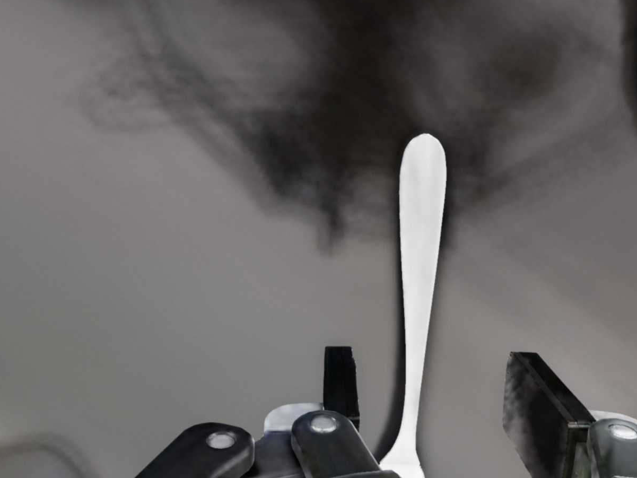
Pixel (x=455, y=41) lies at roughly 18.8 cm from the camera.
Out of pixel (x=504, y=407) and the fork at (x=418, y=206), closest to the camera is pixel (x=504, y=407).
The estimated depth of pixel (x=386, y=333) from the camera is 22.3 cm.
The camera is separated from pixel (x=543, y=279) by 21.5 cm.
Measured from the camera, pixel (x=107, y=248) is 21.2 cm away.
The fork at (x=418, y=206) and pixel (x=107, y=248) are 10.2 cm apart.
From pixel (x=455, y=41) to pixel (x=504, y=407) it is 10.3 cm.
